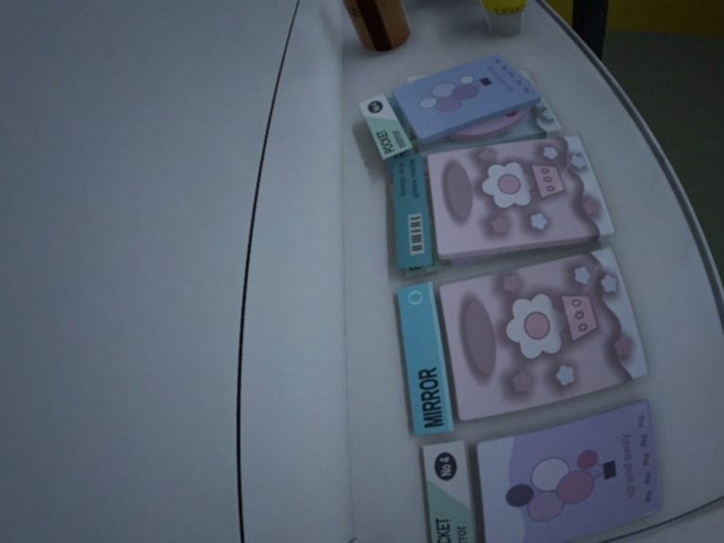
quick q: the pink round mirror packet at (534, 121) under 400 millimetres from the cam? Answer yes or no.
yes
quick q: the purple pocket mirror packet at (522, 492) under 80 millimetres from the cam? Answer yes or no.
no
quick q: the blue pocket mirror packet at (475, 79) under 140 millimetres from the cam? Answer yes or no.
no
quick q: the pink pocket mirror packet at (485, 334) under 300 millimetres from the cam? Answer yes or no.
yes
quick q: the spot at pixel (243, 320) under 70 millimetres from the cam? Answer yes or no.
no
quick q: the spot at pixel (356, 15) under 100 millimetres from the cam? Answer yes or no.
no
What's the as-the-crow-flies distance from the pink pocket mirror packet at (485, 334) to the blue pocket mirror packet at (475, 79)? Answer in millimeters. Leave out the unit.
213
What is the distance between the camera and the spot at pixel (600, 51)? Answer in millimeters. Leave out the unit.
482
